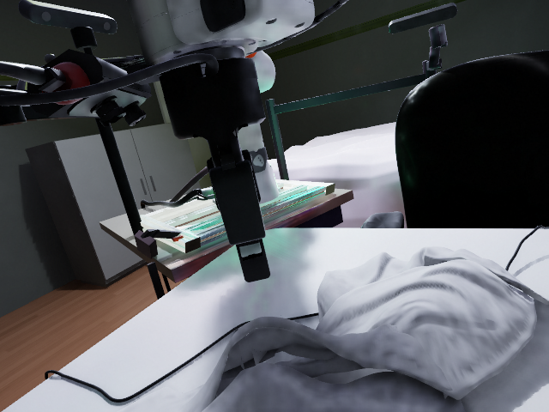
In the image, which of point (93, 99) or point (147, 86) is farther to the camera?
point (147, 86)

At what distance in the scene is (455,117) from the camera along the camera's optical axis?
94.5 cm

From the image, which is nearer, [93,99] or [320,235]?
[93,99]

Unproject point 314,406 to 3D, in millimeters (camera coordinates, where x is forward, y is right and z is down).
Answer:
(272, 33, 165)

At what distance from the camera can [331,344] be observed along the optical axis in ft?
0.978

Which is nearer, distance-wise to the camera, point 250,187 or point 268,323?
point 250,187

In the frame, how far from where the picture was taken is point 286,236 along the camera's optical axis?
759mm

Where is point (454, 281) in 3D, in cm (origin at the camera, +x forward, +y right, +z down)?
(33.7, 18.4, 7.8)

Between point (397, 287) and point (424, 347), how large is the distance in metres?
0.075

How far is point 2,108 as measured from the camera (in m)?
0.653

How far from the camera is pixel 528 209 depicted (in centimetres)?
91.1

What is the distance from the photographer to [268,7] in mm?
185

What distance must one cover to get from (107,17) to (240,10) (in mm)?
650

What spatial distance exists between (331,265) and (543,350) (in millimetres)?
306

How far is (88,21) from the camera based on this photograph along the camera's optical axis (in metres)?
0.646

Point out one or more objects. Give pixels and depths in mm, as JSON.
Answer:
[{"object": "white cloth", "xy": [457, 307], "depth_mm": 319}]

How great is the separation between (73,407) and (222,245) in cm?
44.1

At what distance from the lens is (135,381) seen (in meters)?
0.395
